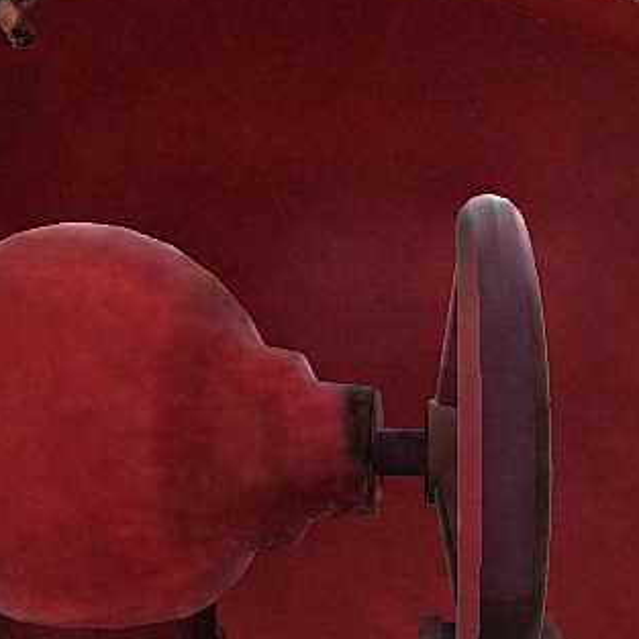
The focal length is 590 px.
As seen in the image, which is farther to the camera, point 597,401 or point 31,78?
point 31,78

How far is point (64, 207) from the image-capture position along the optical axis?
0.983ft

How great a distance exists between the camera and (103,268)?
0.124 metres

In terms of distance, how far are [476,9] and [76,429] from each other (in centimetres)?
26.6

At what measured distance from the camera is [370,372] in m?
0.253

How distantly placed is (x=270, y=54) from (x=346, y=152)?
2.83 inches

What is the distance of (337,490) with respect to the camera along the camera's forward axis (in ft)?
0.414

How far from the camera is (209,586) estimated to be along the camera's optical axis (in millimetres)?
128

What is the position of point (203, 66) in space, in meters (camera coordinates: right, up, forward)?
(-0.066, 0.131, 0.291)

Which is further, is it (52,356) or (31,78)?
(31,78)

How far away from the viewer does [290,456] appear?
0.126 metres

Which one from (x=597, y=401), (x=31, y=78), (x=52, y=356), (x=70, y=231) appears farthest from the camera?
(x=31, y=78)

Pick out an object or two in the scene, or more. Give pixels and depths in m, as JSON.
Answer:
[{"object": "red hydrant valve", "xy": [35, 450], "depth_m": 0.103}]

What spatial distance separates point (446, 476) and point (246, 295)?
16.5cm

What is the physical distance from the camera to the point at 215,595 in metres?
0.135

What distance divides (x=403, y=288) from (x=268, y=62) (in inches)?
5.40

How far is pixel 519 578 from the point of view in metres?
0.075

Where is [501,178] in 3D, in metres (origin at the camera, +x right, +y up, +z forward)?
(0.080, 0.064, 0.250)
